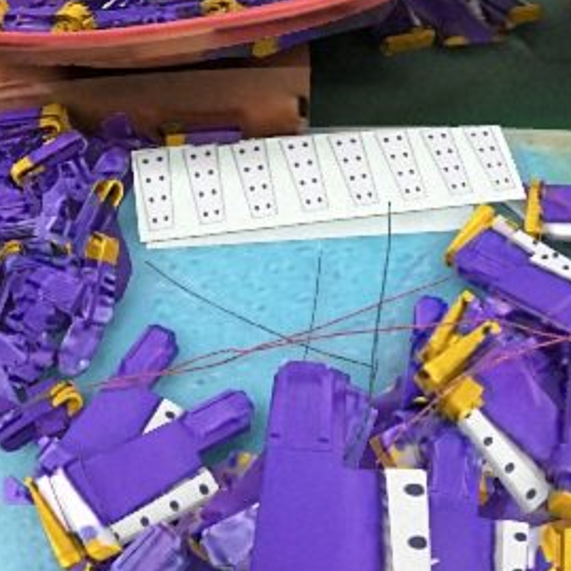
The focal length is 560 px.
Does point 71,429 lie farther from the camera than point 126,523? Yes or no? Answer: Yes
Measure point 94,234 to point 306,472, straight line. (Unit: cm) Answer: 16.2 cm
Quick one: point 306,472 or point 323,168, which is farther out from the camera? Answer: Point 323,168
Which one's nearer, point 175,569 or point 94,234? Answer: Point 175,569
Quick check: how far is point 323,168 from point 175,569, in cm? Answer: 19.4 cm
